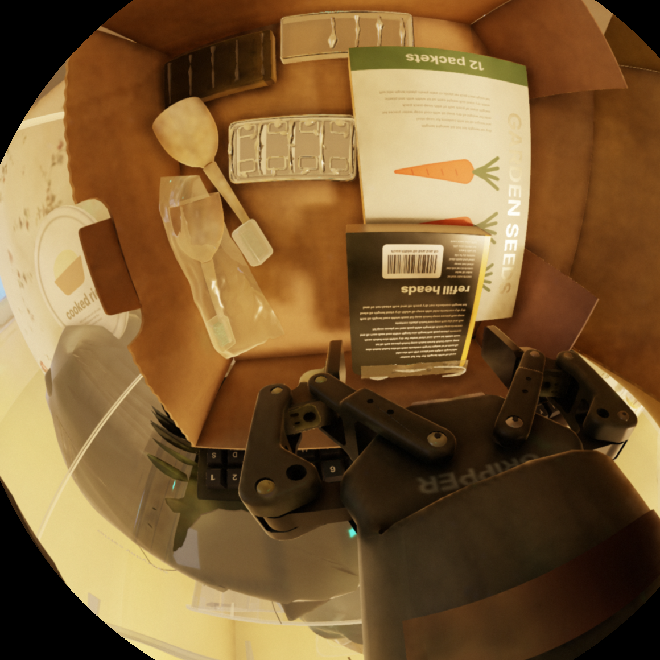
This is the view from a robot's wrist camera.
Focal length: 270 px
the clear blade tray @ column 289, row 147 in-plane TCP correction	75mm to the left / 120mm up
three-part fingertip move to the clear rectangular container @ column 325, row 37	54mm to the left / 199mm up / 9mm forward
measured fingertip distance to pixel column 546, row 174	168mm
